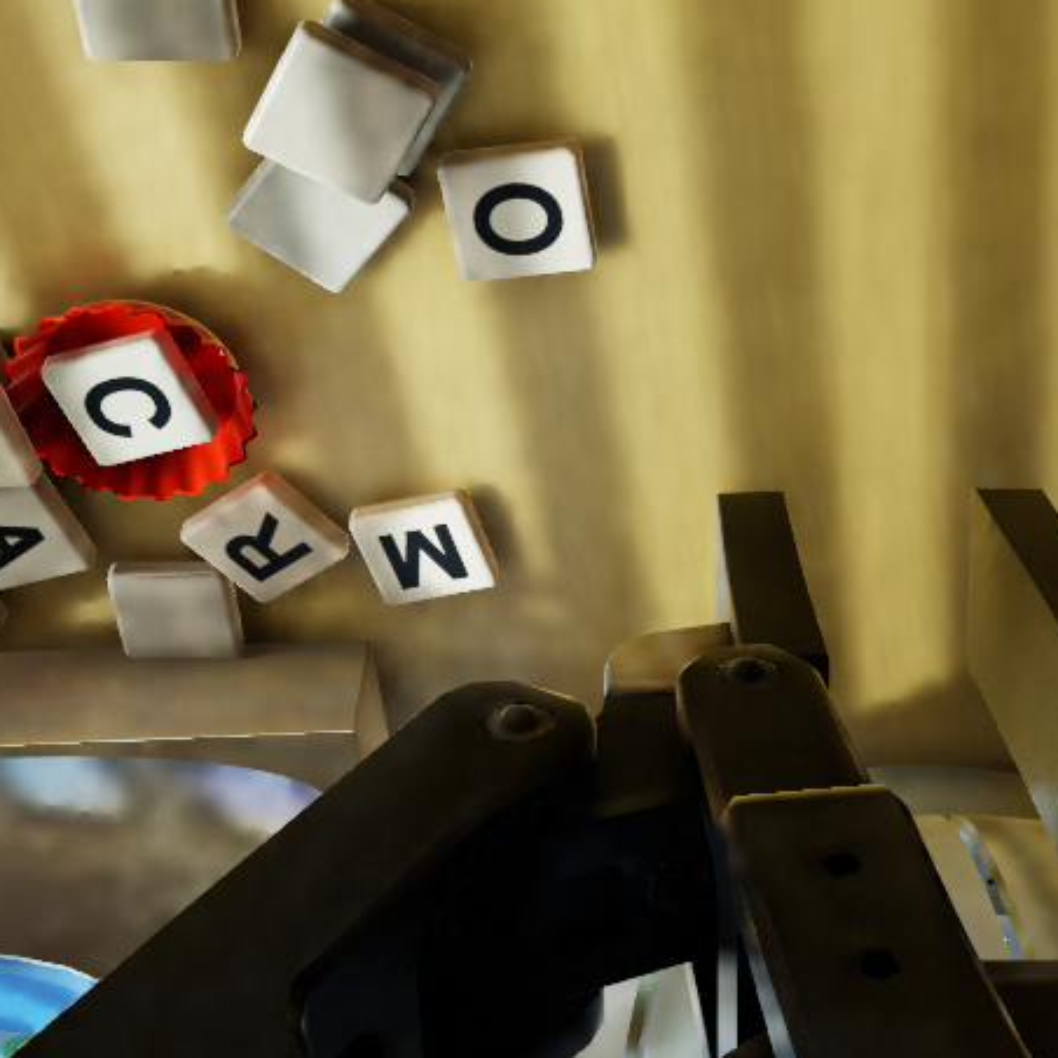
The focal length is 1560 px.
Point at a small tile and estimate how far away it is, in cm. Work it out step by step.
Pixel: (427, 532)
Edge pixels: (365, 558), (484, 535)
Span in pixels = √((484 - 365)² + (558 - 535)²) = 121 px
True span ≈ 1.9 cm
Depth = focal length · true span / span in pixels = 1560 · 1.9 / 121 = 24.5 cm
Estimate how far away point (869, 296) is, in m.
0.220
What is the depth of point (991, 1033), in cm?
8.0
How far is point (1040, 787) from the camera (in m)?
0.145
